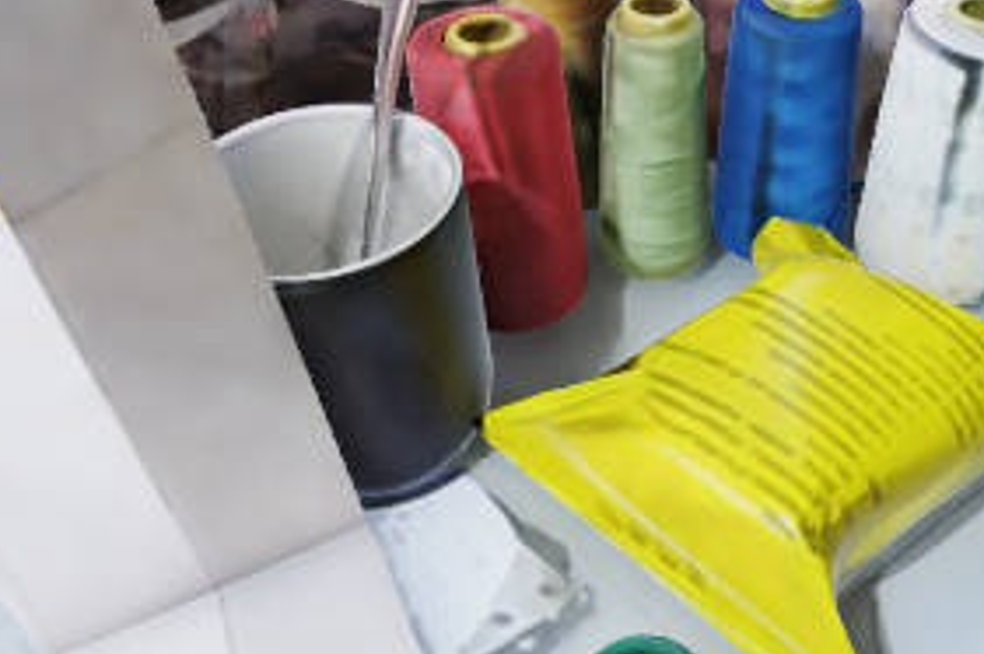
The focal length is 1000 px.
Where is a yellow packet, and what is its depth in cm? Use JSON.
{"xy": [744, 466], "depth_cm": 25.9}
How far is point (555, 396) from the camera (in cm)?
30.9
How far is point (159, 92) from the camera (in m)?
0.202
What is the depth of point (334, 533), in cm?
29.2
